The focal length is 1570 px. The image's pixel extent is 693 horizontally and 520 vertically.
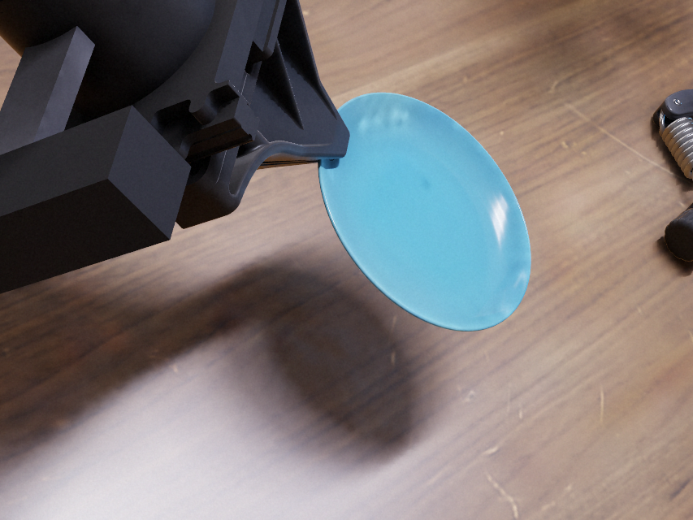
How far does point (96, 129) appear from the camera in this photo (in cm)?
39.9

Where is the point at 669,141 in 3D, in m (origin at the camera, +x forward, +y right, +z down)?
(0.763, 0.157, -0.057)

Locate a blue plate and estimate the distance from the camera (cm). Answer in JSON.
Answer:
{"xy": [418, 170], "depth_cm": 59.7}

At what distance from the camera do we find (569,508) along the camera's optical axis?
628mm

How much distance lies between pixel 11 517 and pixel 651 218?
34.8 centimetres

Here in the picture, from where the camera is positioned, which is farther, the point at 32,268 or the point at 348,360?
the point at 348,360

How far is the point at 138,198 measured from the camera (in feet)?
1.28

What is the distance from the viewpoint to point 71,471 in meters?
0.55

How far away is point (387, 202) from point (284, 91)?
0.07 meters

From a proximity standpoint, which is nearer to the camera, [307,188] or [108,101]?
[108,101]

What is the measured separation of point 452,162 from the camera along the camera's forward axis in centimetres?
61.0

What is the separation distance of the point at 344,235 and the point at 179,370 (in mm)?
87

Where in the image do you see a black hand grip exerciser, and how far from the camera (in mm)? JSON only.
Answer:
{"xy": [686, 242], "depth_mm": 720}

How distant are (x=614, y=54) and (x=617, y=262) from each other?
132 mm

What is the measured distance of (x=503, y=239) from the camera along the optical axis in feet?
1.99

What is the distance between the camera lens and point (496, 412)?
63.9 centimetres

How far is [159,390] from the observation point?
580 mm

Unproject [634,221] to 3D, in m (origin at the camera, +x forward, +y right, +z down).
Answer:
(0.733, 0.134, -0.018)

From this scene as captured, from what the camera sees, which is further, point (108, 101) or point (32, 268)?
point (108, 101)
